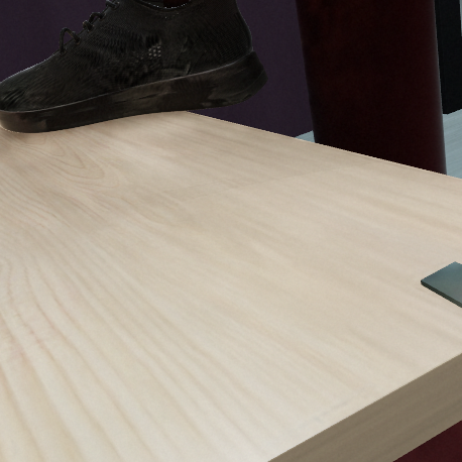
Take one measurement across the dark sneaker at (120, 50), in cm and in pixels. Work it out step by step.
Actual span ≈ 10.6 cm
Edges: (110, 2), (135, 115)
Apparent span = sqrt((135 - 110)^2 + (115 - 2)^2) = 116 px
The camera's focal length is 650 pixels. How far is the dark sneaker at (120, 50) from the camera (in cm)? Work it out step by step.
Distance from the camera = focal length * actual span / apparent span = 650 * 10.6 / 116 = 59.4 cm
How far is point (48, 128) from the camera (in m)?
0.621
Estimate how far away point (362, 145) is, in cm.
64.6
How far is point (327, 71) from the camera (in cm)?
64.2
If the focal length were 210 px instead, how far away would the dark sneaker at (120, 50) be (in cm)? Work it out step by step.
Distance from the camera = focal length * actual span / apparent span = 210 * 10.6 / 116 = 19.2 cm
